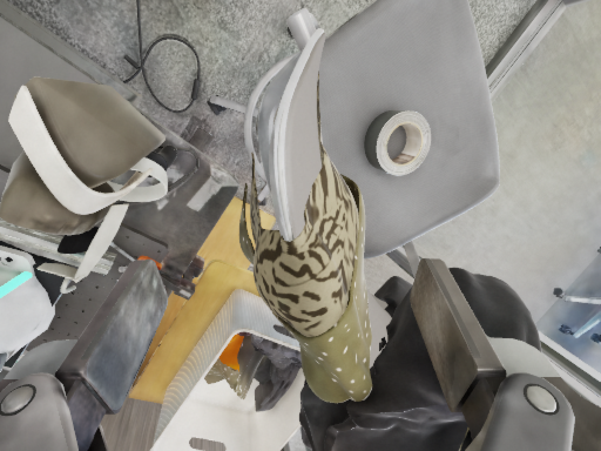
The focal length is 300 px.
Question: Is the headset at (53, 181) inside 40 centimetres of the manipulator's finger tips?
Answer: yes

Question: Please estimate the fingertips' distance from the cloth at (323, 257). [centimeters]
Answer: 8.0 centimetres

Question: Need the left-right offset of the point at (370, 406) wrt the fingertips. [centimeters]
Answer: 5.8 centimetres to the right

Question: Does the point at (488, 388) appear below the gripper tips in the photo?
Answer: yes

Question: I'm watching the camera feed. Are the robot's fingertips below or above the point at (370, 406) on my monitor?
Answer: above

